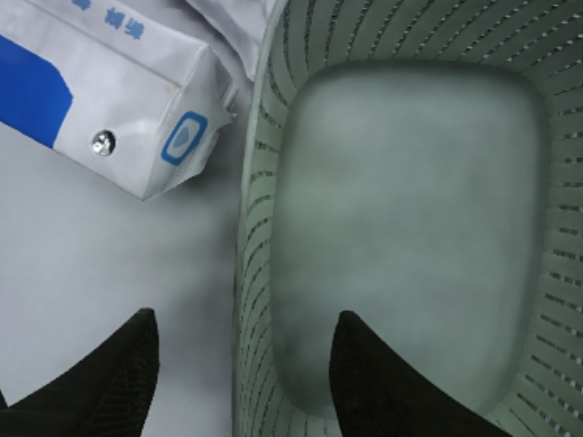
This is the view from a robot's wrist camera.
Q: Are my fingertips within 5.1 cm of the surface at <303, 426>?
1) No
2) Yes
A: 1) No
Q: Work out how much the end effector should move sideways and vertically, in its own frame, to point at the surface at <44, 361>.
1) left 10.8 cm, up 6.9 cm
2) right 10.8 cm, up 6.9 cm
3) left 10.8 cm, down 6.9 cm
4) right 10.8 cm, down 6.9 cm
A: 3) left 10.8 cm, down 6.9 cm
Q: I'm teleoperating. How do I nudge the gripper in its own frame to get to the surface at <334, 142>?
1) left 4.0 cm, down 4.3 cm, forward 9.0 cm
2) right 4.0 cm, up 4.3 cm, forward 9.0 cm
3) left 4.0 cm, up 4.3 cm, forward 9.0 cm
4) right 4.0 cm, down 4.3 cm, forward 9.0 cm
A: 2) right 4.0 cm, up 4.3 cm, forward 9.0 cm
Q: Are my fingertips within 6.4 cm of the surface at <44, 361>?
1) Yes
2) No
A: 2) No
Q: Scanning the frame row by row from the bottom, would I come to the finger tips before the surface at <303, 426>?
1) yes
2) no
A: 2) no
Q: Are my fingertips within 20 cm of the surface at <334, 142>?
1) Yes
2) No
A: 1) Yes
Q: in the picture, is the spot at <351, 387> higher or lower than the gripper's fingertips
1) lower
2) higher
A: 1) lower
